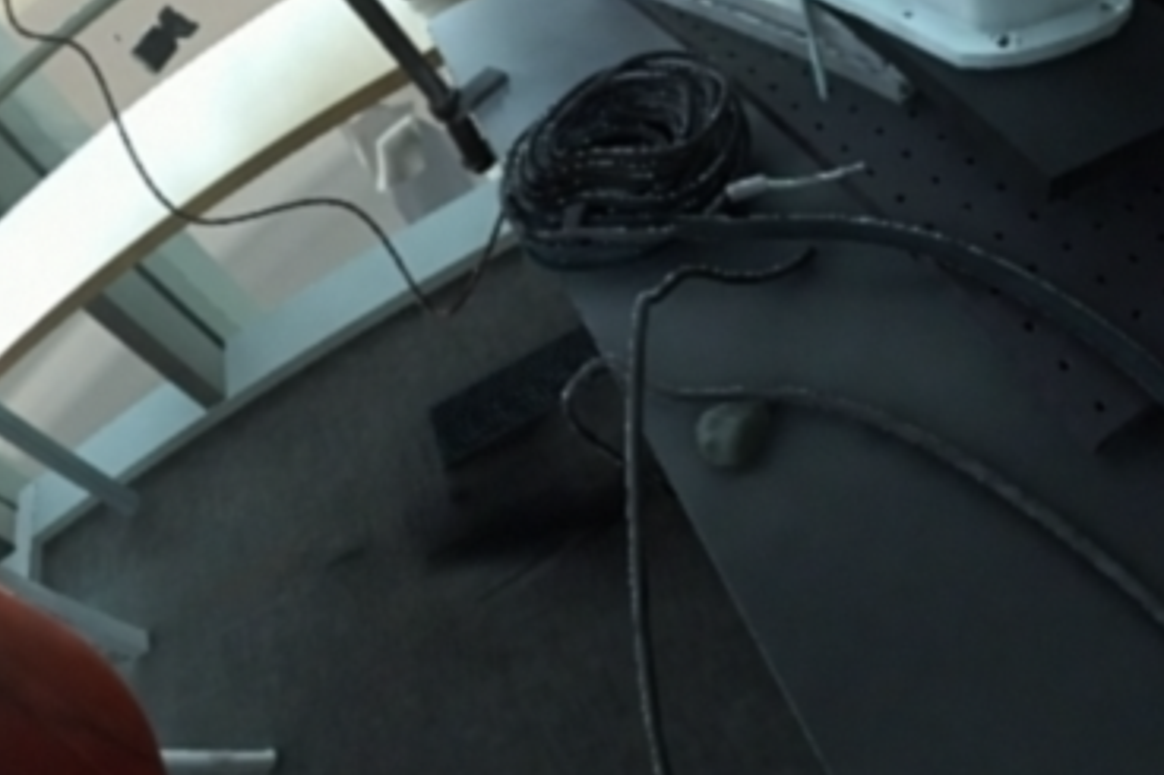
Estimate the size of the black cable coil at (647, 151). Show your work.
Actual size ≈ 15.5 cm
Edge pixels: (509, 221), (742, 104)
Size in the image = sqrt((742 - 509)^2 + (221 - 104)^2) = 261 px
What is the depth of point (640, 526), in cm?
26.8
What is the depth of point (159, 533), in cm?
152.8
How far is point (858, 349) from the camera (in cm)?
35.8
